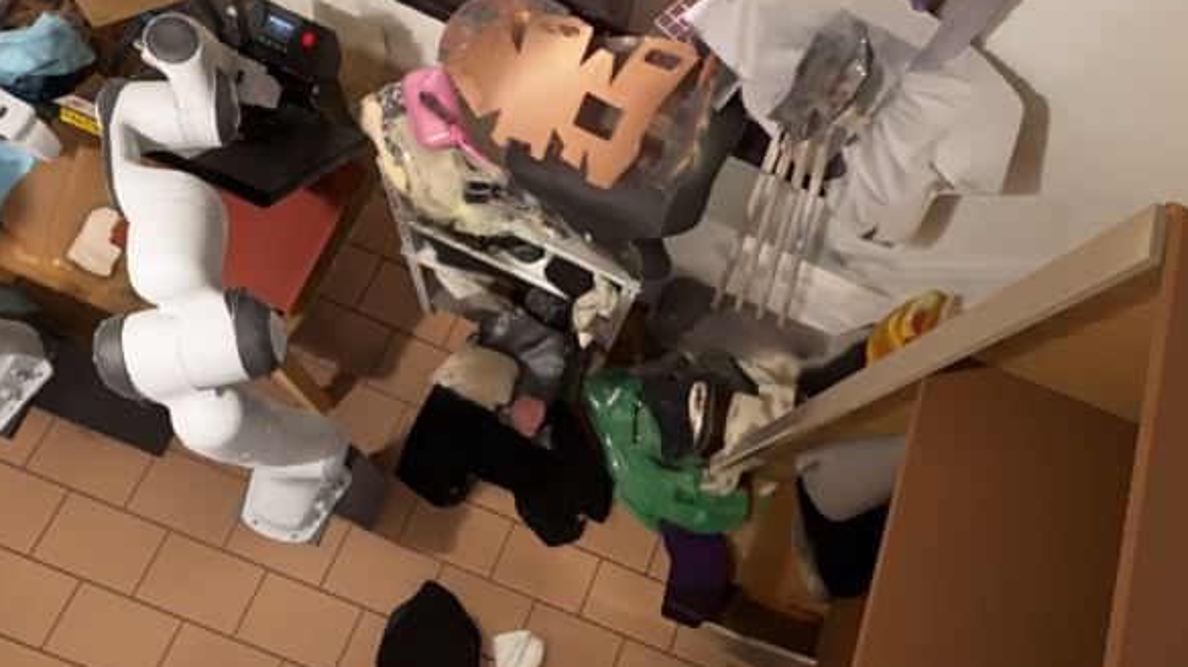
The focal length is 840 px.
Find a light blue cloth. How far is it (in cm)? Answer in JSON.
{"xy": [47, 35], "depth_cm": 169.5}
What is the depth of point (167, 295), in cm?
101.6
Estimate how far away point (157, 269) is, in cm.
99.6
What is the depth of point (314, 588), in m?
2.318
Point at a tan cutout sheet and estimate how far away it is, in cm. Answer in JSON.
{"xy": [495, 66], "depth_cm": 154.6}
